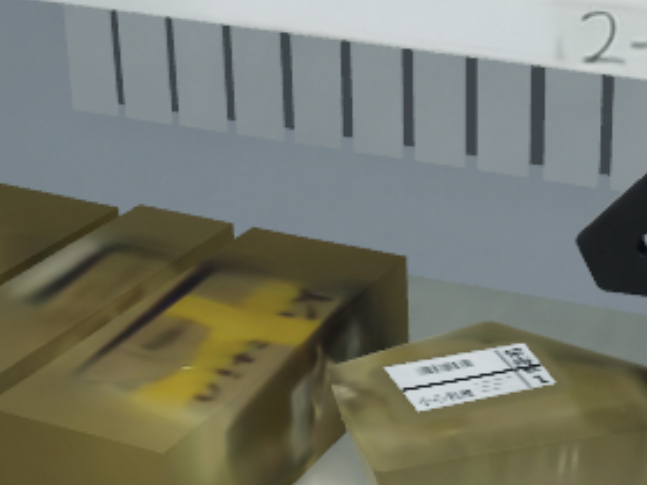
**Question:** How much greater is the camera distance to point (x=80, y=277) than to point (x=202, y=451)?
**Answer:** 0.8ft

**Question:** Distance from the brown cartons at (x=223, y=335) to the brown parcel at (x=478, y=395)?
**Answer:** 0.8ft

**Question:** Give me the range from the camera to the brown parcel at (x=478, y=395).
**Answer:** 4.4ft

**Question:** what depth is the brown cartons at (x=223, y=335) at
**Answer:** 4.6ft

